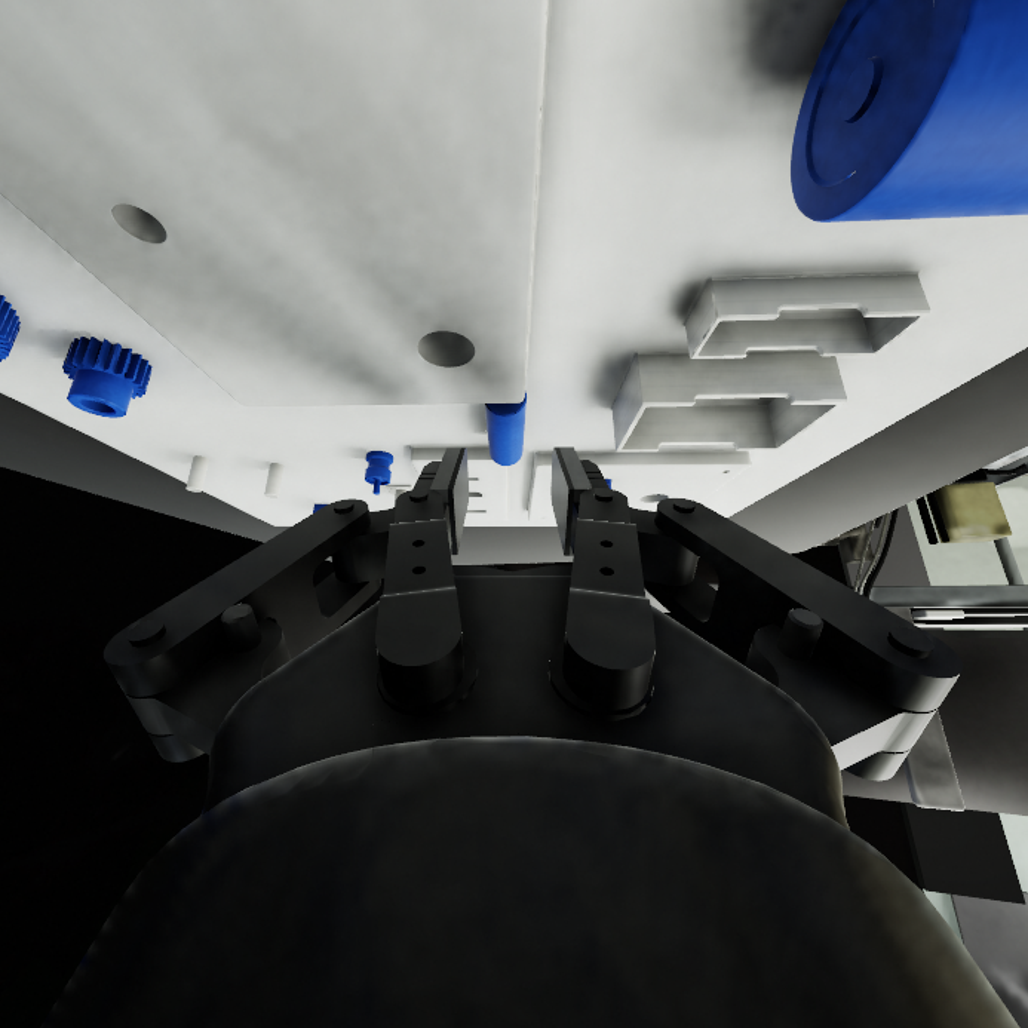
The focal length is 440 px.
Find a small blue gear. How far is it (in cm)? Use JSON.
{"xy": [114, 367], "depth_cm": 14.9}
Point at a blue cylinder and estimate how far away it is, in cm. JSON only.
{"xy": [502, 450], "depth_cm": 19.0}
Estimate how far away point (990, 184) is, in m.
0.06
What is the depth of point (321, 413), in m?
0.19
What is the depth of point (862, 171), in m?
0.06
